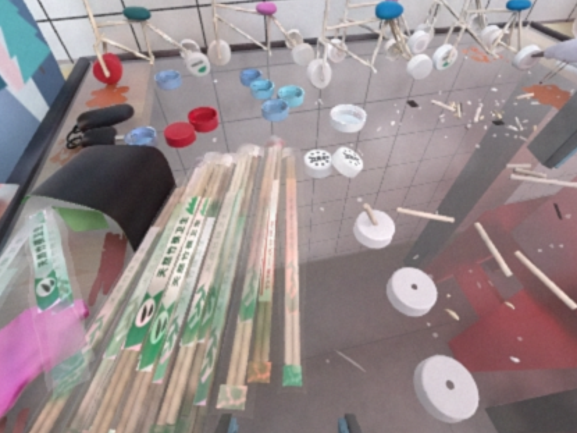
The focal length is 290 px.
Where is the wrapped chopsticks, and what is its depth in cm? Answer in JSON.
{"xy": [180, 302], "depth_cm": 18.7}
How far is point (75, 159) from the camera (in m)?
0.267
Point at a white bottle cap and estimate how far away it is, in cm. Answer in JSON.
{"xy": [434, 378], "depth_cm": 16.0}
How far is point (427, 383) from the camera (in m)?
0.158
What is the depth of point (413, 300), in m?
0.189
